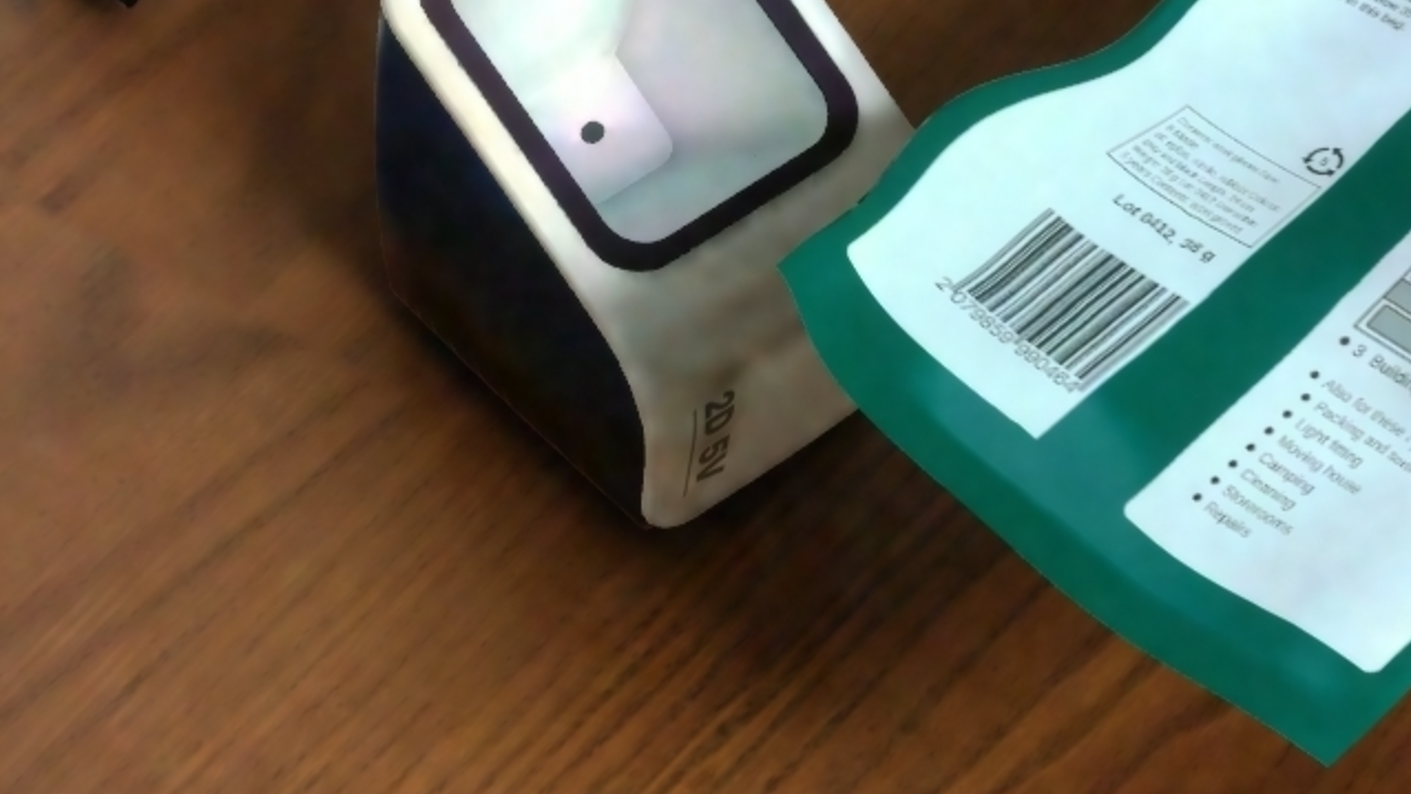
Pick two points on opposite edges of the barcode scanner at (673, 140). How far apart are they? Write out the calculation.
True size ~ 11.0 cm
Endpoints: (418, 318), (840, 24)
Size in the image = sqrt((840 - 418)**2 + (318 - 24)**2) = 514 px
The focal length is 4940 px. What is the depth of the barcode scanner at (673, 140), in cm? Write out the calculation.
Depth = focal length * true size / size in the image = 4940 * 11.0 / 514 = 105.7 cm
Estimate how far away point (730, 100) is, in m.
1.060
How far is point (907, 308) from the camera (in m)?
0.937
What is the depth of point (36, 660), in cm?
101.3
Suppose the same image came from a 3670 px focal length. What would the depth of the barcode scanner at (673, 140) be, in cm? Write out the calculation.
Depth = focal length * true size / size in the image = 3670 * 11.0 / 514 = 78.5 cm
